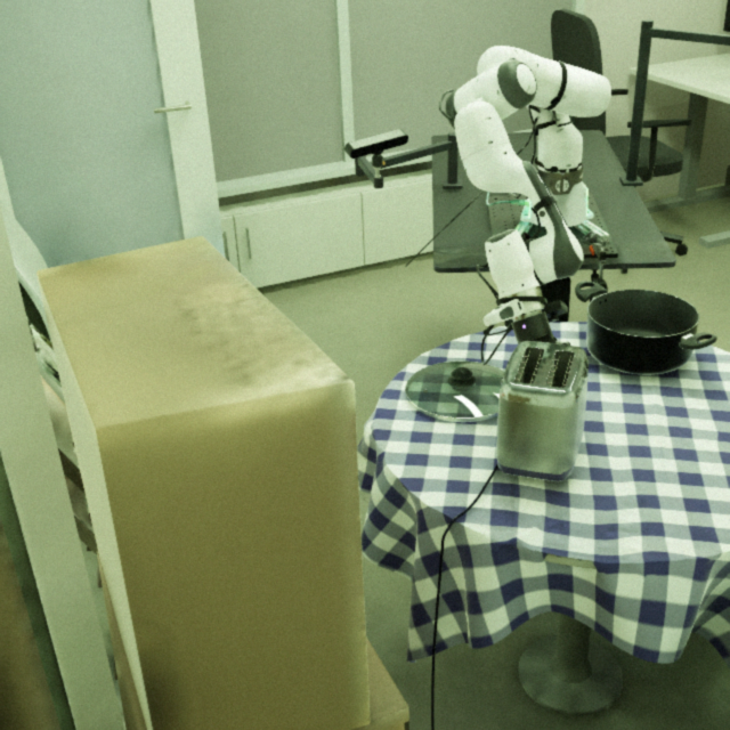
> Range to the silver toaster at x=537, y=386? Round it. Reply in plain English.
Around 6 ft.
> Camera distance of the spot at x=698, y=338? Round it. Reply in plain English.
I'd say 7 ft.
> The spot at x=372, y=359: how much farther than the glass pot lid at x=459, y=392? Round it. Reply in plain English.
6 ft behind.
